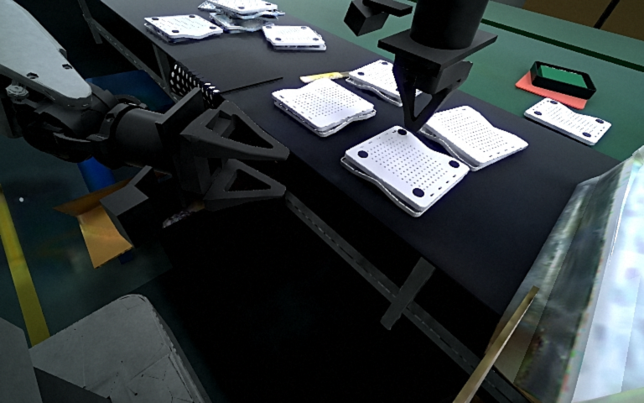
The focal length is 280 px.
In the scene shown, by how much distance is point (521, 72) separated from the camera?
2.037 ft

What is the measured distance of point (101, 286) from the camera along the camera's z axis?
92.7 cm

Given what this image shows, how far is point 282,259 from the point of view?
106.4 centimetres

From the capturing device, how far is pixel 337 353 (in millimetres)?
860

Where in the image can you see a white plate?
(385,155)

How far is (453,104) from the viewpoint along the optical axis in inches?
17.69

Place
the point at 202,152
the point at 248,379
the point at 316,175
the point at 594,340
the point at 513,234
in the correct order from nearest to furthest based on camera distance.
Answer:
1. the point at 594,340
2. the point at 202,152
3. the point at 513,234
4. the point at 248,379
5. the point at 316,175

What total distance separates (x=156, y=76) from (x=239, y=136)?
0.571 meters

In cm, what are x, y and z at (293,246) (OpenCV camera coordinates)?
(-11.3, 17.6, 111.0)

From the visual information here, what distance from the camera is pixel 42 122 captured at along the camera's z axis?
0.837 feet

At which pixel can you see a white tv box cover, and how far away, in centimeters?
(547, 112), 47.0 centimeters

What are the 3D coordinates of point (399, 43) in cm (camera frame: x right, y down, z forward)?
(6.9, -14.1, 25.3)

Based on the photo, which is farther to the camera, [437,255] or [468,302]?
[468,302]

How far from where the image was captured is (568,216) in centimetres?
28.3

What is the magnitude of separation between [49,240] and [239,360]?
0.835 m

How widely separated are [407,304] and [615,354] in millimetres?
678

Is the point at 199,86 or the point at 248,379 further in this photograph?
the point at 248,379

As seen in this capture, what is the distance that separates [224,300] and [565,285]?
3.032 ft

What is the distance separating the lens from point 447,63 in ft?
0.762
